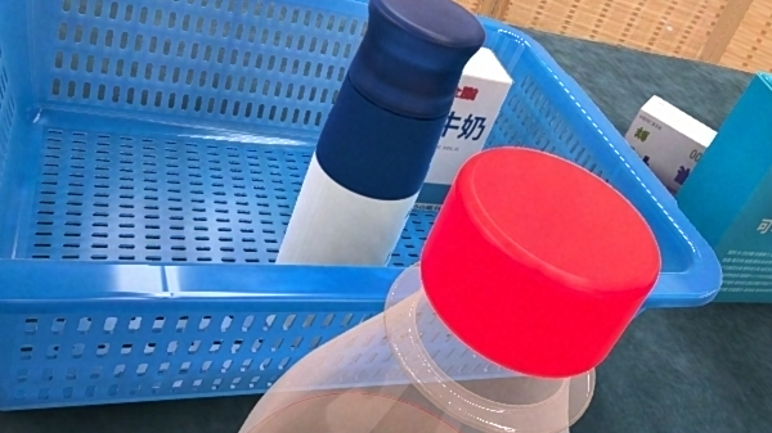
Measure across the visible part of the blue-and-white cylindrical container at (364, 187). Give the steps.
True span ≈ 4.8 cm
Endpoints: (308, 165), (412, 207)
Span in the image = √((412 − 308)² + (207 − 165)²) = 112 px
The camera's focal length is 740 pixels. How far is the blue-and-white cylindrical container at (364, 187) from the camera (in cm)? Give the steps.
Distance from the camera = focal length × true span ÷ span in the image = 740 × 4.8 ÷ 112 = 31.7 cm
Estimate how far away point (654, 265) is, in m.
0.095
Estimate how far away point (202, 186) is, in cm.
42.0
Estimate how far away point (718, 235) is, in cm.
49.0
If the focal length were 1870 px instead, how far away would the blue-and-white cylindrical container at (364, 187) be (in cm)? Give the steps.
Distance from the camera = focal length × true span ÷ span in the image = 1870 × 4.8 ÷ 112 = 80.1 cm
